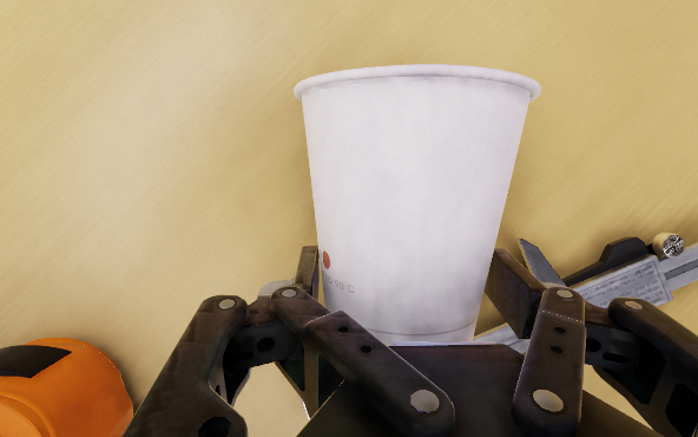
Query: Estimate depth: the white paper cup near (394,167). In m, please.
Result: 0.113
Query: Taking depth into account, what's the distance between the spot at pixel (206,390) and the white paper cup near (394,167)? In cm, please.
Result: 7.7
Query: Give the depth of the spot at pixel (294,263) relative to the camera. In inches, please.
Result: 7.3
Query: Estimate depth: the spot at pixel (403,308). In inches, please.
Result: 4.8
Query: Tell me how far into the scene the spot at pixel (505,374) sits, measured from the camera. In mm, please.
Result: 88
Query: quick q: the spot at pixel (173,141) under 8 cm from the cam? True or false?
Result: false
